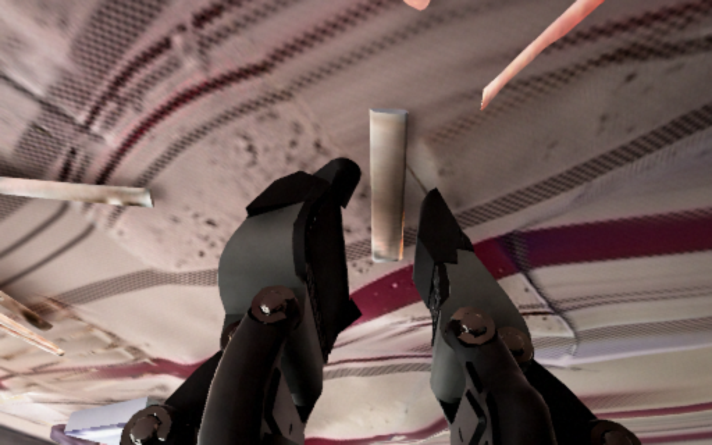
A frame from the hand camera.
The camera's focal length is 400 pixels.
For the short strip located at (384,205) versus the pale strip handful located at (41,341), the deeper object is the pale strip handful.
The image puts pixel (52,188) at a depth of 5 inches.
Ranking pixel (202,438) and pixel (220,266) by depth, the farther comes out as pixel (220,266).
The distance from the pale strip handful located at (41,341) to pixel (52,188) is 4 inches.
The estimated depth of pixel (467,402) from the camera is 3 inches.
